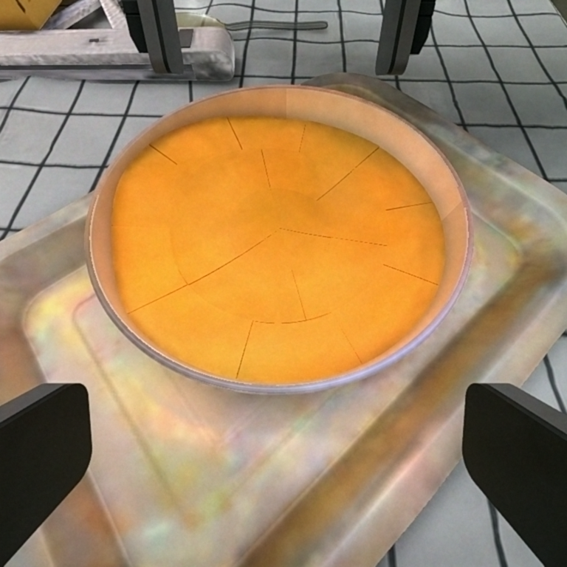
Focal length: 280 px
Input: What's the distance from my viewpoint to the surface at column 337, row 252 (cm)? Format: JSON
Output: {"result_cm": 9.5}
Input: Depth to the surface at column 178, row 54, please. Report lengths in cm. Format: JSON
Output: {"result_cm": 11.9}
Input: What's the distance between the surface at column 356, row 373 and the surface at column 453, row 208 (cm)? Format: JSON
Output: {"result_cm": 6.4}
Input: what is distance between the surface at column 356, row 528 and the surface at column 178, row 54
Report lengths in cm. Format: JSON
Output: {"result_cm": 18.8}
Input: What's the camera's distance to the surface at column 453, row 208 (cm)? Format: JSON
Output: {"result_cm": 9.0}
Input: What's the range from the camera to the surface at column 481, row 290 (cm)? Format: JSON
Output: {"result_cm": 13.7}
